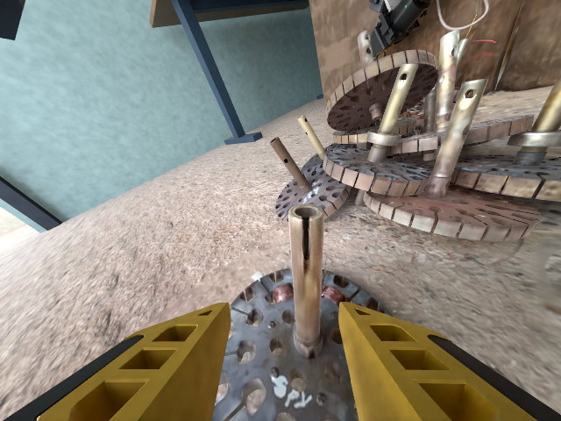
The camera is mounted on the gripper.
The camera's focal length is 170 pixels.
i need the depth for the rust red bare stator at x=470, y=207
About 158 mm

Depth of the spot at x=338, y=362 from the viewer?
About 108 mm

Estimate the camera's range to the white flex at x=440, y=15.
About 403 mm

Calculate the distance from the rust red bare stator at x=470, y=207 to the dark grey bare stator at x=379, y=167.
About 88 mm

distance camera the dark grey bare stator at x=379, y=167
About 207 mm

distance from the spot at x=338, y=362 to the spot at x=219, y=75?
About 1325 mm

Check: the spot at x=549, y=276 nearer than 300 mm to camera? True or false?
True

